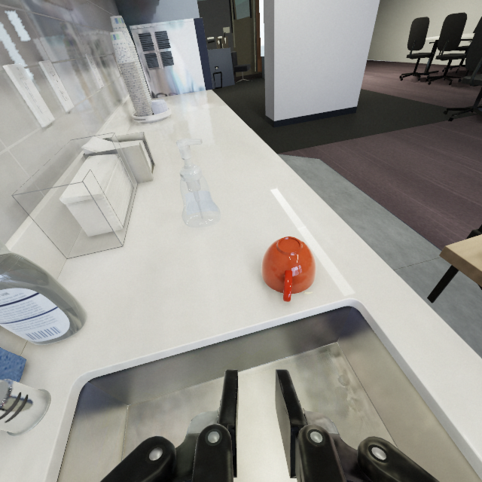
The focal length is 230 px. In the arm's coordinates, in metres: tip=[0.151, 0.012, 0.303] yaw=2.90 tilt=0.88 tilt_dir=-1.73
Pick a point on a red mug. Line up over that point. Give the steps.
Red mug: pixel (293, 266)
Where the gripper would land: (267, 455)
Error right in the picture ≈ 0.058 m
Error up in the picture ≈ 0.187 m
Picture right, in the arm's axes = (cos(yaw), sin(yaw)) = (cos(2.90), sin(2.90)) = (-0.971, 0.239)
Picture up, in the arm's axes = (-sin(yaw), cos(yaw)) = (-0.239, -0.971)
Move = error right * picture right + error up * picture up = 0.058 * (-0.971, 0.239) + 0.187 * (-0.239, -0.971) = (-0.101, -0.168) m
Goal = tip + move = (0.151, 0.012) + (-0.101, -0.168) = (0.050, -0.156) m
Distance to move = sqrt((-0.101)^2 + (-0.168)^2) = 0.196 m
Lined up before moving (within 0.02 m)? 0.196 >= 0.02, so no
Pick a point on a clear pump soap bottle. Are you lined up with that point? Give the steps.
Clear pump soap bottle: pixel (197, 204)
Where the gripper would land: (267, 455)
Error right in the picture ≈ -0.111 m
Error up in the picture ≈ 0.366 m
Picture right, in the arm's axes = (cos(yaw), sin(yaw)) = (cos(2.90), sin(2.90)) = (-0.971, 0.239)
Picture up, in the arm's axes = (-sin(yaw), cos(yaw)) = (-0.239, -0.971)
Move = error right * picture right + error up * picture up = -0.111 * (-0.971, 0.239) + 0.366 * (-0.239, -0.971) = (0.020, -0.382) m
Goal = tip + move = (0.151, 0.012) + (0.020, -0.382) = (0.171, -0.370) m
Distance to move = sqrt(0.020^2 + (-0.382)^2) = 0.383 m
Lined up (within 0.02 m)? 0.383 >= 0.02, so no
